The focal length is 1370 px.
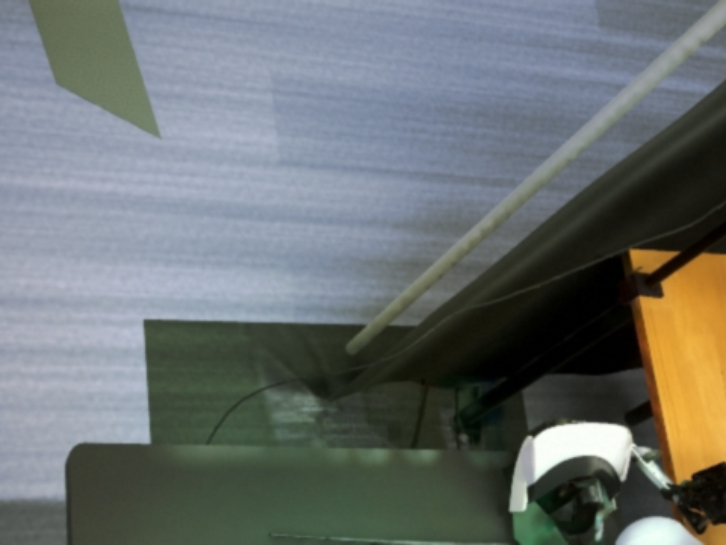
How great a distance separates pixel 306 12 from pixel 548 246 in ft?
4.229

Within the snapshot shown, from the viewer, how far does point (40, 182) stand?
3005mm

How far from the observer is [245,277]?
310.5 cm

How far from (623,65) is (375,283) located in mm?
1087

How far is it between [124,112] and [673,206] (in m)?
1.355

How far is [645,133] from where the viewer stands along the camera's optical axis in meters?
3.734

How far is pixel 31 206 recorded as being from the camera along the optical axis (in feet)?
9.761

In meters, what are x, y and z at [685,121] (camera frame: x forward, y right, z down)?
(1.964, 0.466, -0.217)

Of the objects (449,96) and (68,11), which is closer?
(68,11)

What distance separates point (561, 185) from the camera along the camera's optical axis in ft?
11.660

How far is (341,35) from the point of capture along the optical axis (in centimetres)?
346.8

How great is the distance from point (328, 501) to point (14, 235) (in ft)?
3.922

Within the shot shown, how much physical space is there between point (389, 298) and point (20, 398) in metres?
0.890

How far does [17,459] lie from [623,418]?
145.9 cm

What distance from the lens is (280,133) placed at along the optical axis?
3.287 meters

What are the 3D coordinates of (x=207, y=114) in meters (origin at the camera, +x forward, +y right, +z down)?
(3.232, -0.365, -0.372)

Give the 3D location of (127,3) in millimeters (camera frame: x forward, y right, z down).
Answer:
(3265, -559, -638)

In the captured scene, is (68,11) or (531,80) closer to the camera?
(68,11)

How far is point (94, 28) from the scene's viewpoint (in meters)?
3.201

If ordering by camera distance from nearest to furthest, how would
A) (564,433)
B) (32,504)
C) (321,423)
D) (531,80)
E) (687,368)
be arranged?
(564,433) → (687,368) → (32,504) → (321,423) → (531,80)

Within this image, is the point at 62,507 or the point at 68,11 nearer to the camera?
the point at 62,507

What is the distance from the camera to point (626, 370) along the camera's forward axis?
3.398 metres

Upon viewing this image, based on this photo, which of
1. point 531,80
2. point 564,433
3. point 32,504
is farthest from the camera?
point 531,80
